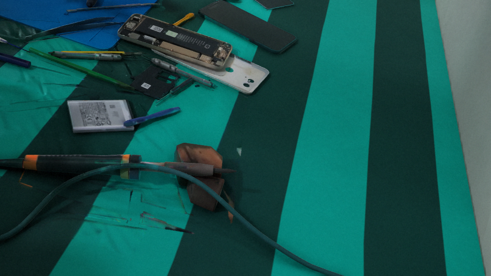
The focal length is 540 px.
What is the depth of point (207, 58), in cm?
74.3
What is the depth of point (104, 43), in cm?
72.5
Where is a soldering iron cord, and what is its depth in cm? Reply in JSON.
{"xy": [13, 232], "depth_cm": 46.2}
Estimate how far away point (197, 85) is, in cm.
70.5
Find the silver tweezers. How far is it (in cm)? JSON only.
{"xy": [60, 29], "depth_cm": 71.2}
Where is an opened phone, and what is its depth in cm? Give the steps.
Location: (155, 34)
Opposite edges: (123, 23), (227, 58)
Size in pixels = √((227 - 123)² + (58 - 23)²) = 110 px
Actual size ≈ 15.5 cm
Depth = focal length × actual size / size in pixels = 540 × 15.5 / 110 = 76.1 cm
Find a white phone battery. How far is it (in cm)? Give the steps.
Location: (81, 119)
Opposite edges: (70, 116), (132, 114)
Size in pixels = √((132 - 70)² + (116 - 114)²) = 62 px
Actual size ≈ 7.0 cm
Depth = focal length × actual size / size in pixels = 540 × 7.0 / 62 = 61.0 cm
